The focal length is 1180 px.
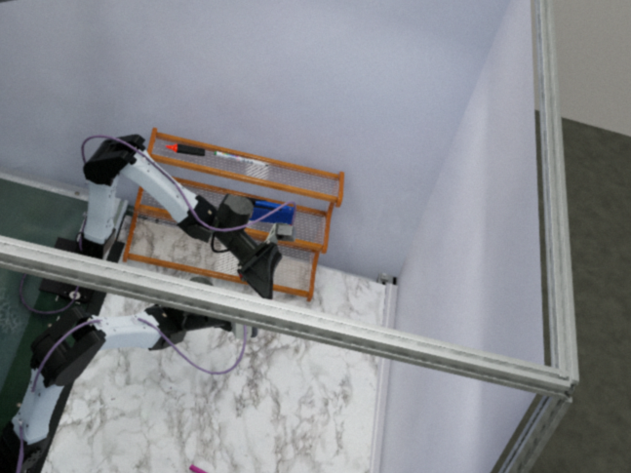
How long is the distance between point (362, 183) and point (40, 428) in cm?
106.6

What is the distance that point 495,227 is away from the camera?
2.224 meters

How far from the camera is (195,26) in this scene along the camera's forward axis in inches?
111.21

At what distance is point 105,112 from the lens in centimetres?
301.7

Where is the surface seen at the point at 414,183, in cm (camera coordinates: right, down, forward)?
(25.5, -13.5, 303.4)

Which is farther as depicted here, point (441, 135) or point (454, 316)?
point (441, 135)

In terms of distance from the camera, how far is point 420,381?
2558 millimetres

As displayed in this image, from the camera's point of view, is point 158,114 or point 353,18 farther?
point 158,114

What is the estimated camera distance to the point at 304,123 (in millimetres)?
2956

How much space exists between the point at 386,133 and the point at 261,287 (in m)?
0.562

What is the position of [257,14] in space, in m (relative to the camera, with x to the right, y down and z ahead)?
(-0.135, -0.522, 2.778)

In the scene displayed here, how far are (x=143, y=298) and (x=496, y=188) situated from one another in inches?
36.64

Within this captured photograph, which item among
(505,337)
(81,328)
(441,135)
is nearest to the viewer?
(505,337)

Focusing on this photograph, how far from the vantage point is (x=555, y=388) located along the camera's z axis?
1.654 m

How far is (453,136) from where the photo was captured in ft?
9.589

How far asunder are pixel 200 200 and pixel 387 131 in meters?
0.528

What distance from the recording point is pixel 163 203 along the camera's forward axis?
8.826 feet
